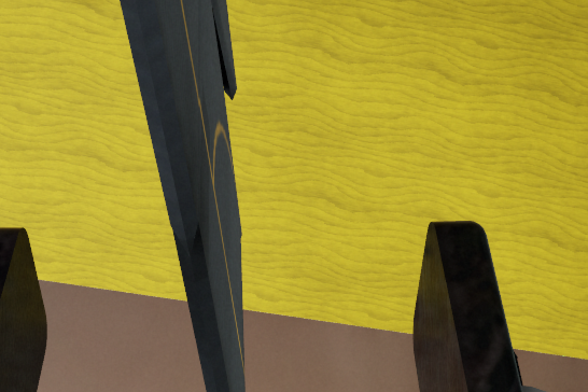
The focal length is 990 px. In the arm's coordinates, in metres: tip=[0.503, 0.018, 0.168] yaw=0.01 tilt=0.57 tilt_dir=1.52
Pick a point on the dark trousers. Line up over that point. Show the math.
Dark trousers: pixel (201, 166)
Spot straight below the gripper: (227, 185)
Gap right in the image: about -0.004 m
Gap up in the image: about 0.010 m
Image right, in the arm's axes = (cos(yaw), sin(yaw)) = (cos(0.01), sin(0.01)) = (1.000, 0.010)
Image up, in the arm's axes = (-sin(yaw), cos(yaw)) = (-0.010, 1.000)
Move = gap right * image right + gap up * image up = -0.004 * (1.000, 0.010) + 0.010 * (-0.010, 1.000) = (-0.004, 0.010) m
Target = tip + move = (0.503, 0.018) + (-0.004, 0.010) = (0.499, 0.028) m
Distance to move = sqrt((-0.004)^2 + 0.010^2) = 0.011 m
Lined up before moving (within 0.02 m)? 0.011 < 0.02, so yes
